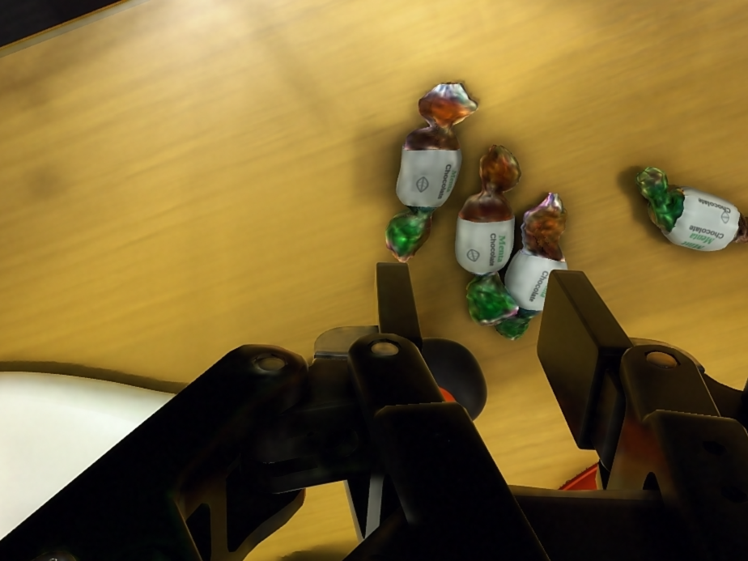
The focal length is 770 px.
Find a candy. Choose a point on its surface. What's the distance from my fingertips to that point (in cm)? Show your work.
Where the fingertips would meet: pixel (473, 304), depth ~ 17.2 cm
Candy: pixel (432, 151), depth ~ 26.1 cm
Ahead = object depth - fingertip depth = 26.1 - 17.2 = 8.9 cm
Right of the fingertips ~ 0.1 cm
Down from the fingertips ~ -5.0 cm
Straight-line distance = sqrt(ahead**2 + right**2 + down**2) = sqrt(8.9**2 + 0.1**2 + (-5.0)**2) = 10.2 cm
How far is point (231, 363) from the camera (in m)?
0.118
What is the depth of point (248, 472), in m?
0.123
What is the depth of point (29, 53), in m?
0.263
